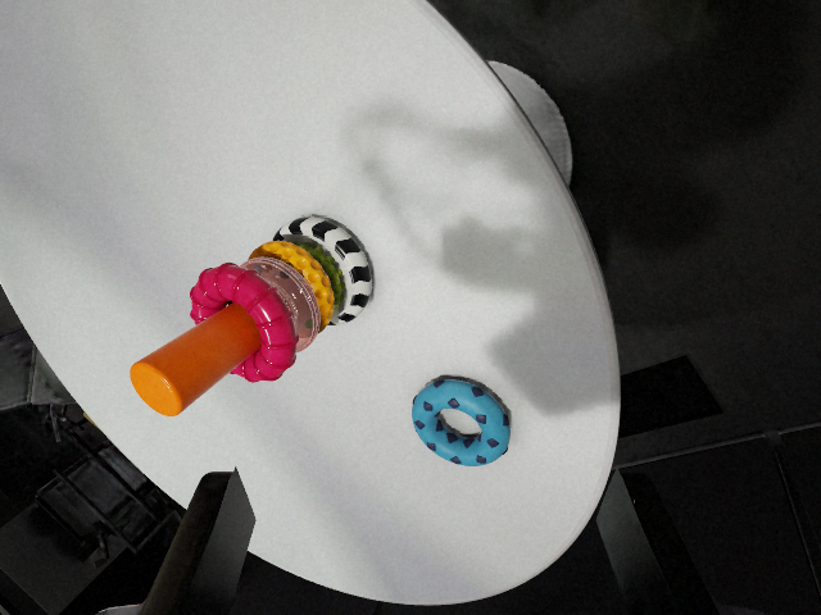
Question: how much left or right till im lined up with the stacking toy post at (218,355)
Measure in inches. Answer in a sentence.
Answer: The left-right offset of the stacking toy post at (218,355) with respect to the end effector is 5.0 in left.

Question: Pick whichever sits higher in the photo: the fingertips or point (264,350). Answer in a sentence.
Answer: In the photo, point (264,350) appears higher than the fingertips.

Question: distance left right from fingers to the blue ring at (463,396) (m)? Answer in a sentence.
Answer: Compared with the fingertips, the blue ring at (463,396) sits off to the side by 0.043 m right.

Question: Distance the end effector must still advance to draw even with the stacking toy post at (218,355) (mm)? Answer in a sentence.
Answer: The forward distance from the fingertips along the approach axis to the stacking toy post at (218,355) is 147 mm.

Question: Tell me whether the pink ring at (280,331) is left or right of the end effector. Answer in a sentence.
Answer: To center on the pink ring at (280,331), the arm must translate left.

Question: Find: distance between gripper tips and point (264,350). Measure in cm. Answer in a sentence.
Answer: The separation between the fingertips and point (264,350) measures 22.8 cm.

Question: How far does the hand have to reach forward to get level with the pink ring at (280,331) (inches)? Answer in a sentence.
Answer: The remaining forward travel before the fingers are even with the pink ring at (280,331) is 6.7 in.

